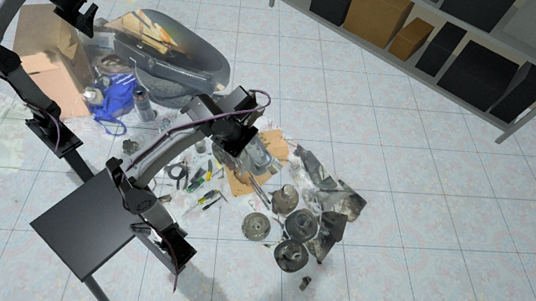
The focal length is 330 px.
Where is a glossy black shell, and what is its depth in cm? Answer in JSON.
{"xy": [206, 75], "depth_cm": 165.9}
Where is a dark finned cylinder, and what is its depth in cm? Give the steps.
Location: (300, 221)
Endpoints: (294, 211), (308, 240)
Span in pixels = sqrt((308 - 294)^2 + (240 - 211)^2) = 32 px
Real span: about 14.3 cm
Distance = focal length * real span / span in pixels = 330 * 14.3 / 32 = 147.5 cm
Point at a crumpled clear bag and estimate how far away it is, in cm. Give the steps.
Location: (313, 203)
Endpoints: (304, 188), (317, 214)
Span in pixels = sqrt((317 - 304)^2 + (214 - 188)^2) = 29 px
Real span: about 14.7 cm
Distance = focal length * real span / span in pixels = 330 * 14.7 / 29 = 167.3 cm
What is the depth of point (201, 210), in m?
1.541
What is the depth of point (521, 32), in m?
1.640
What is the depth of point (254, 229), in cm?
146.6
